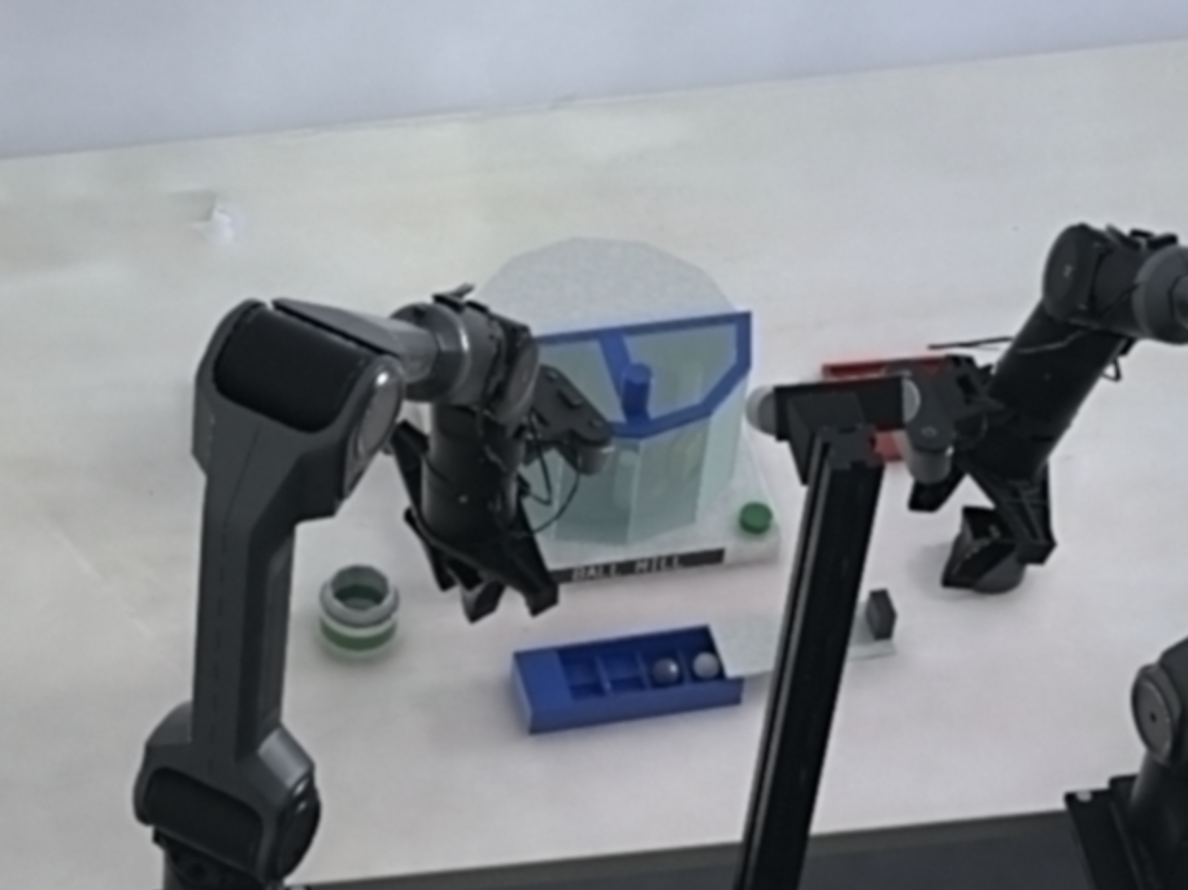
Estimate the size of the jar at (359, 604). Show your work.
Actual size: about 6.3 cm
Opposite edges: (355, 661), (362, 563)
Size in pixels = sqrt((362 - 355)^2 + (661 - 563)^2) = 98 px
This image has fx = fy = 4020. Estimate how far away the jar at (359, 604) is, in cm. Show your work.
Distance from the camera = focal length * actual size / size in pixels = 4020 * 6.3 / 98 = 258.4 cm
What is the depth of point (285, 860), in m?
2.29
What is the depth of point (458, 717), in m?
2.58
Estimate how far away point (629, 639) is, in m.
2.60
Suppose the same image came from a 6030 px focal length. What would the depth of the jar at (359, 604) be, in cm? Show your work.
Distance from the camera = focal length * actual size / size in pixels = 6030 * 6.3 / 98 = 387.6 cm
